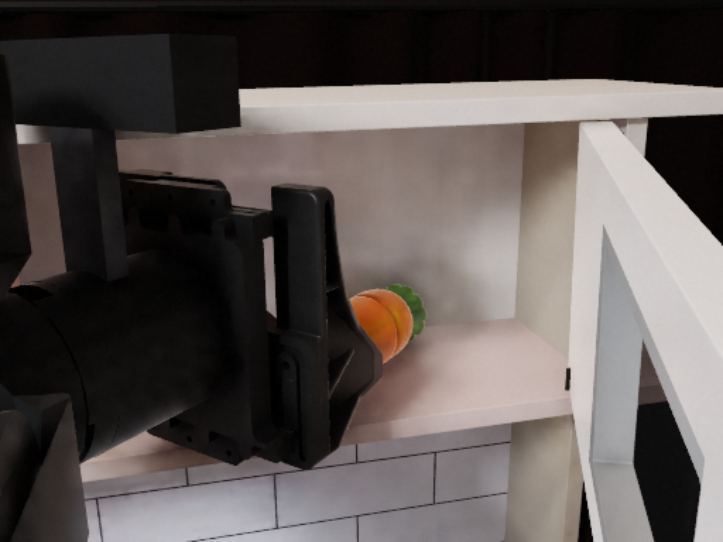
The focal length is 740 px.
real distance pixel x=524, y=295 to pixel x=342, y=532: 18 cm
distance from camera to pixel x=521, y=287: 43 cm
estimated depth of pixel x=168, y=527: 42 cm
point-to-point distance pixel x=521, y=287–pixel x=199, y=20: 80 cm
